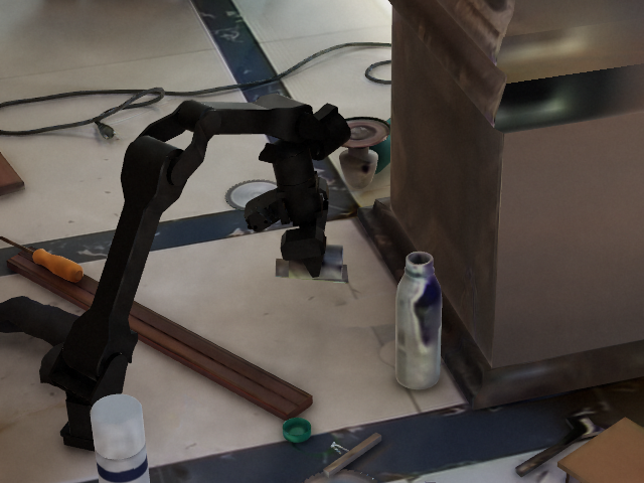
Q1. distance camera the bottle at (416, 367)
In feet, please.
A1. 7 ft

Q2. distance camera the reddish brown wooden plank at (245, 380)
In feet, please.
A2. 7 ft

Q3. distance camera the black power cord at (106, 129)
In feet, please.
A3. 9 ft

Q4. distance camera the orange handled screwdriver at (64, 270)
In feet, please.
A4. 7 ft

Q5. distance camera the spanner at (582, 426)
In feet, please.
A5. 6 ft

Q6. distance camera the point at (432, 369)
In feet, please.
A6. 7 ft

